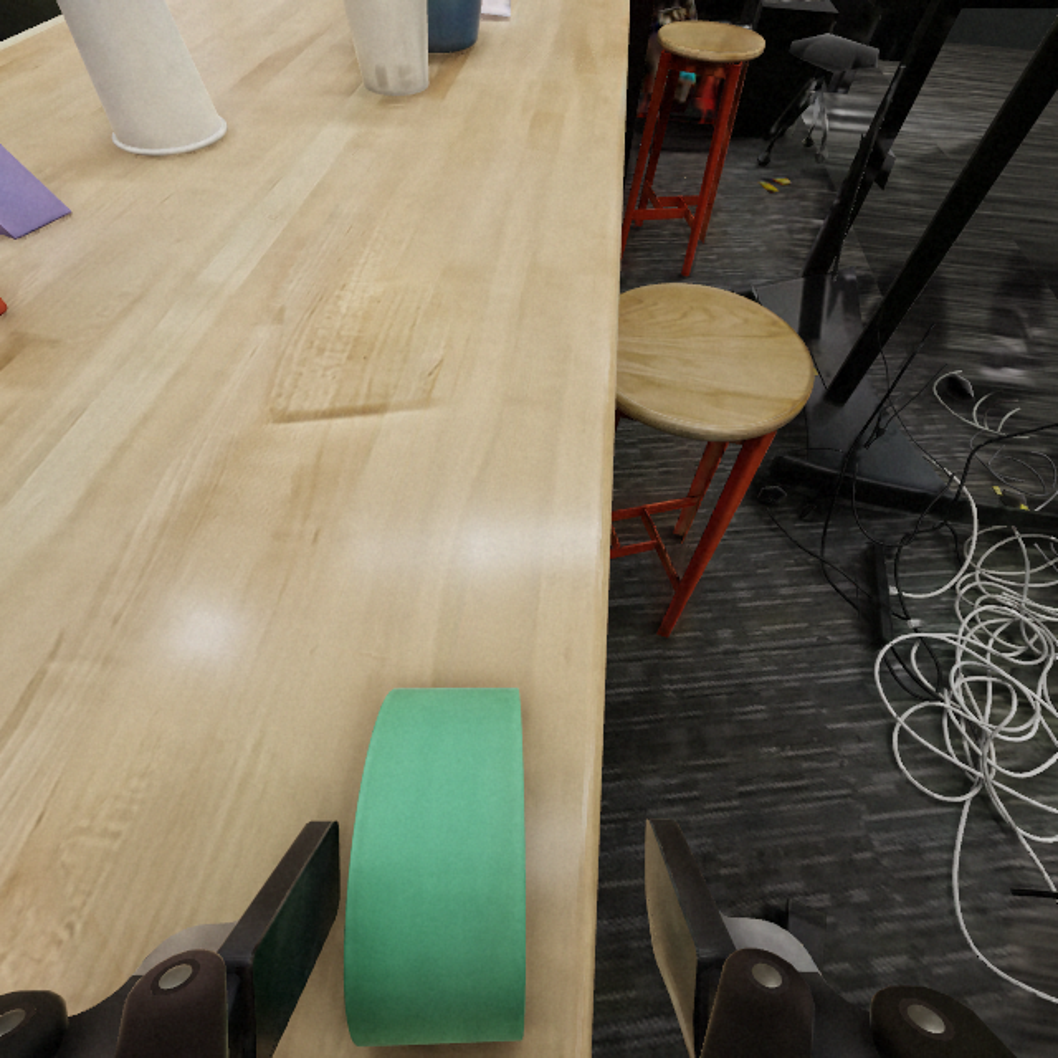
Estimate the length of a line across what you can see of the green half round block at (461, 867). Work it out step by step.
Real size: about 3.6 cm
Endpoints: (349, 867), (525, 867)
Apparent size = 525 - 349 = 176 px
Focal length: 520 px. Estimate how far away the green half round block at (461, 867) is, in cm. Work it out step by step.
Depth = focal length * real size / apparent size = 520 * 3.6 / 176 = 10.6 cm
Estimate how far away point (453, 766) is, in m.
0.121
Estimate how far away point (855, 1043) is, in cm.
7.0
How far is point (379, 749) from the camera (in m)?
0.123
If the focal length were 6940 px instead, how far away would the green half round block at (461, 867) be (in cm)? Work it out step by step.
Depth = focal length * real size / apparent size = 6940 * 3.6 / 176 = 142.0 cm
